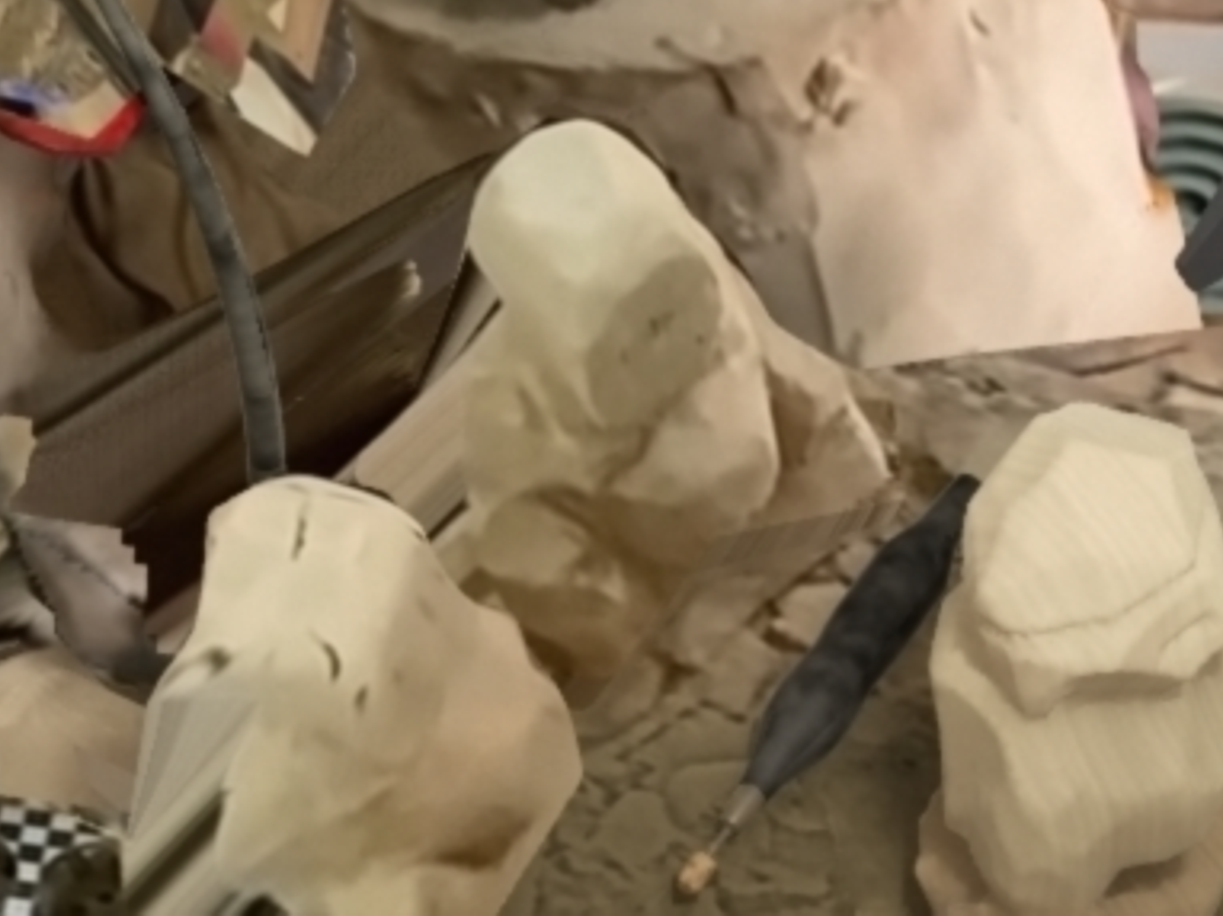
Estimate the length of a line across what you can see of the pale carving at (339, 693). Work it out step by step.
True size ~ 10.8 cm
Opposite edges: (153, 693), (560, 693)
Size in the image = 560 - 153 = 407 px
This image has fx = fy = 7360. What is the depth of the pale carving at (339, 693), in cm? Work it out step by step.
Distance = focal length * true size / size in the image = 7360 * 10.8 / 407 = 195.3 cm
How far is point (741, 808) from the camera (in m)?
1.961
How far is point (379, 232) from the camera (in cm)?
209.9
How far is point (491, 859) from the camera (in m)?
1.914
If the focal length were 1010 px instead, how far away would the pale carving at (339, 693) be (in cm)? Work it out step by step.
Distance = focal length * true size / size in the image = 1010 * 10.8 / 407 = 26.8 cm
